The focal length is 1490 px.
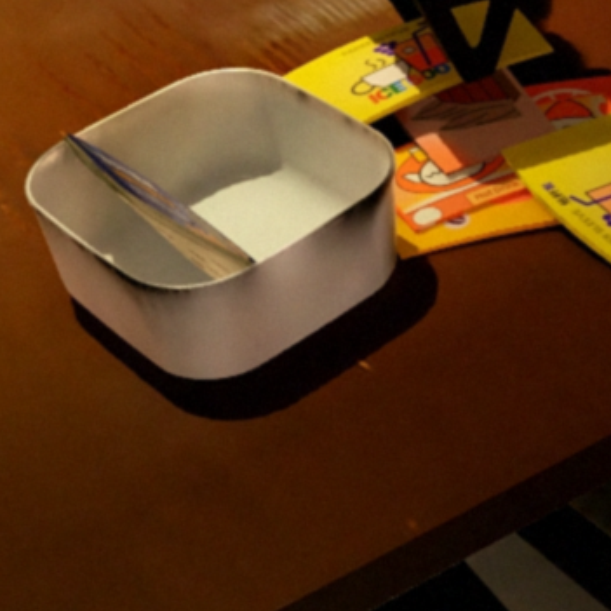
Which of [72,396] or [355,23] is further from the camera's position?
[355,23]

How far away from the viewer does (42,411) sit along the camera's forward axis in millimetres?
574

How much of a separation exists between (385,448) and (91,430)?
0.113 meters

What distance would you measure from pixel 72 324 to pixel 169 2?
261mm

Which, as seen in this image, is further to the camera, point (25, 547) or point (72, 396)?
point (72, 396)

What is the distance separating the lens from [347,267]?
22.62 inches

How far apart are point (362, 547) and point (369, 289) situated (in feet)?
0.417

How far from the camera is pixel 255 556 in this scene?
50.3 cm

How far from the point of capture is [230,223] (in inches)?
25.39

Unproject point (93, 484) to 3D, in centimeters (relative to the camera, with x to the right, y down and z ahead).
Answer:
(-7.7, 6.5, 54.0)

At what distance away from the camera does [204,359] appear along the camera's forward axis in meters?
0.560

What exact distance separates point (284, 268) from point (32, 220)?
0.168 m

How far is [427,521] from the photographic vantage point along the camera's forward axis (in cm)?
50.4

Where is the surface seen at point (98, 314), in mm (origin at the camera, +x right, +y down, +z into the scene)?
(-82, 4, 599)

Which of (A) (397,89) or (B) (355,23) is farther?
(B) (355,23)

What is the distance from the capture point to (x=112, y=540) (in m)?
0.517

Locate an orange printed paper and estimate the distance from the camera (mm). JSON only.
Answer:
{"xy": [413, 199], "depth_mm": 637}

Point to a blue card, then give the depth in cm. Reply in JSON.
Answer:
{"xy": [188, 220], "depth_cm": 60.6}

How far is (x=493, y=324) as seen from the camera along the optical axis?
1.895 ft
